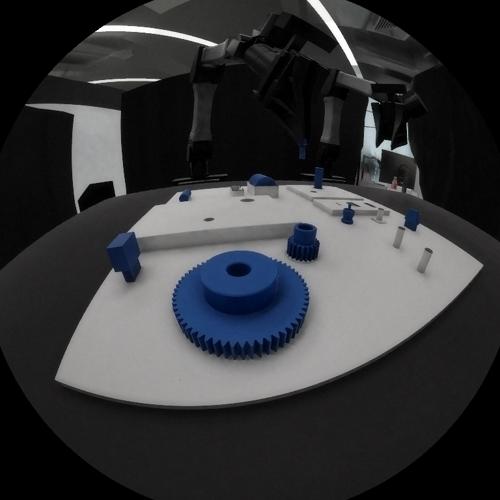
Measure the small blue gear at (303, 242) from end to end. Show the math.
True size: about 2.2 cm
Opposite edges: (287, 240), (319, 244)
Size in the image = sqrt((319 - 287)^2 + (244 - 240)^2) = 32 px
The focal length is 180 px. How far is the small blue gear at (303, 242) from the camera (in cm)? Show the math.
Distance from the camera = focal length * true size / size in the image = 180 * 2.2 / 32 = 12.4 cm
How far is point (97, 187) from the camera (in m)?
1.10
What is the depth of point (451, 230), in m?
0.20
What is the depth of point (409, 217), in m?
0.17
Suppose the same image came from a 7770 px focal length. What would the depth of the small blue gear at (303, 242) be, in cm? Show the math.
Distance from the camera = focal length * true size / size in the image = 7770 * 2.2 / 32 = 534.2 cm
